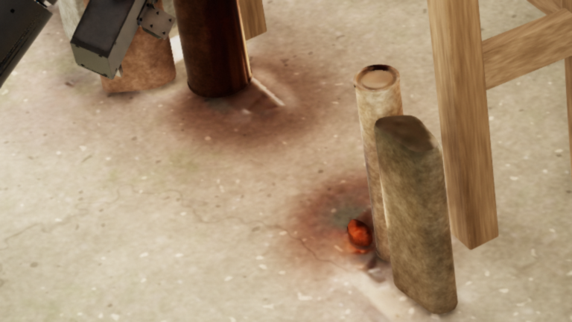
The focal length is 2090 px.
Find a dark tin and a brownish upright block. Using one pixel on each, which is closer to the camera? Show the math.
Dark tin: pixel (210, 56), depth ≈ 309.7 cm
Brownish upright block: pixel (431, 280), depth ≈ 266.3 cm
Comparison: 266.3 < 309.7
Closer to the camera: brownish upright block
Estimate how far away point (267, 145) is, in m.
3.034
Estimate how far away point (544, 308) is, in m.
2.687
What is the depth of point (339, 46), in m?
3.207
